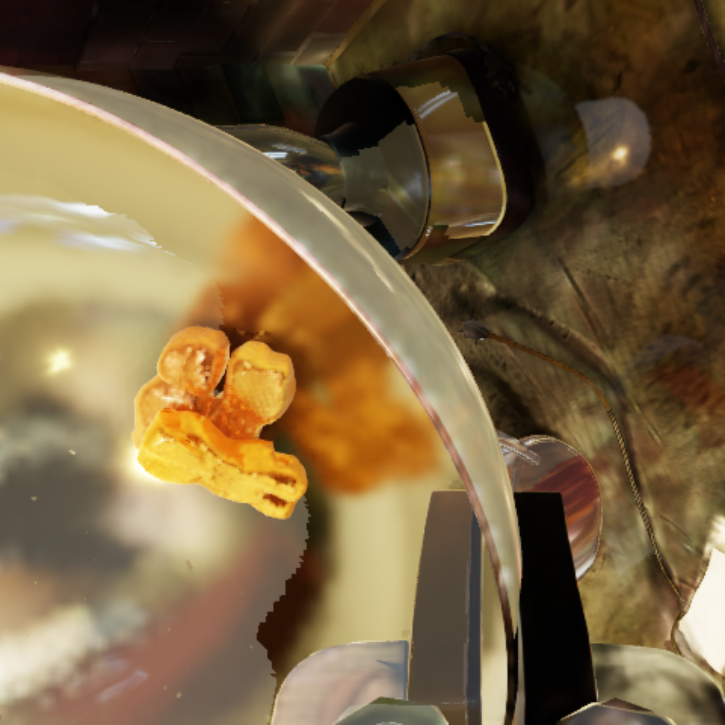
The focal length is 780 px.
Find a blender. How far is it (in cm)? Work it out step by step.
Position in the image: (402, 136)
Edge pixels: (389, 66), (480, 250)
Apparent size = sqrt((480 - 389)^2 + (250 - 66)^2) = 205 px
Actual size ≈ 19.4 cm
Depth = focal length * actual size / apparent size = 780 * 19.4 / 205 = 73.8 cm
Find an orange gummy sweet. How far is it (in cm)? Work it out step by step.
Position in the image: (198, 447)
Edge pixels: (143, 435), (306, 488)
Apparent size = sqrt((306 - 143)^2 + (488 - 435)^2) = 171 px
Actual size ≈ 2.8 cm
Depth = focal length * actual size / apparent size = 780 * 2.8 / 171 = 12.8 cm
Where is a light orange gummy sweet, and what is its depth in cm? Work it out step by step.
Position in the image: (252, 373)
Edge pixels: (235, 439), (273, 350)
Apparent size = sqrt((273 - 235)^2 + (439 - 350)^2) = 97 px
Actual size ≈ 1.7 cm
Depth = focal length * actual size / apparent size = 780 * 1.7 / 97 = 13.7 cm
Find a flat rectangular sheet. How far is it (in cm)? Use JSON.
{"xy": [715, 610], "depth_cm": 71.7}
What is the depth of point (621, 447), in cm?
74.5
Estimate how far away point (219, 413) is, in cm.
13.7
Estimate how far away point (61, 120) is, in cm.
10.0
